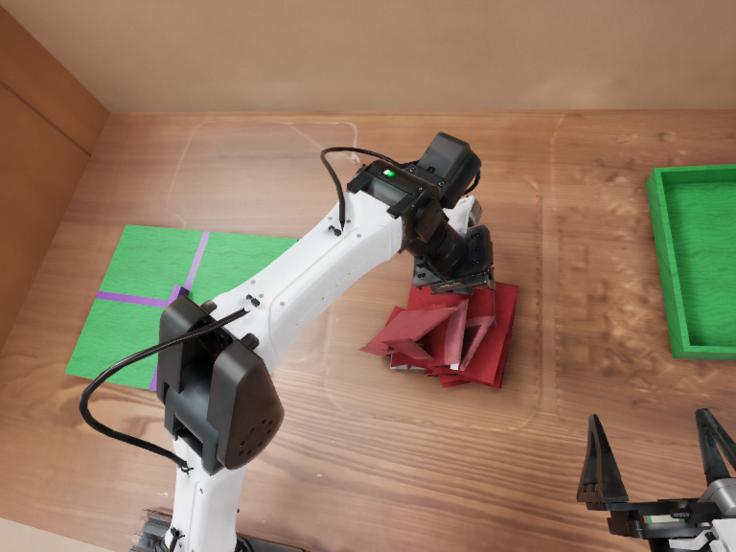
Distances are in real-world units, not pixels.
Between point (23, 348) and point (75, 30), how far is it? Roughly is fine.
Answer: From point (75, 30) to point (23, 348) it is 59 centimetres.
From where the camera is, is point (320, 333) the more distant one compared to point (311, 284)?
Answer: yes
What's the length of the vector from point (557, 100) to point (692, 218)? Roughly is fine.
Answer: As the crow flies, point (557, 100) to point (692, 218) is 29 centimetres.
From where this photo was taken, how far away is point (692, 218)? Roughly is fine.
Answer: Point (692, 218) lies at roughly 70 centimetres from the camera.
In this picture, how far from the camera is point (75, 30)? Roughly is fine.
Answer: From the viewpoint of this photo, point (75, 30) is 86 centimetres away.
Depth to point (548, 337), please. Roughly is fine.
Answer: The estimated depth of point (548, 337) from the camera is 68 centimetres.
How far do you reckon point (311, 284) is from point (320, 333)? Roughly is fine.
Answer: Measured point to point, point (311, 284) and point (320, 333) are 39 centimetres apart.
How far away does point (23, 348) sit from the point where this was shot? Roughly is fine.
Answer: The camera sees point (23, 348) at a depth of 88 centimetres.
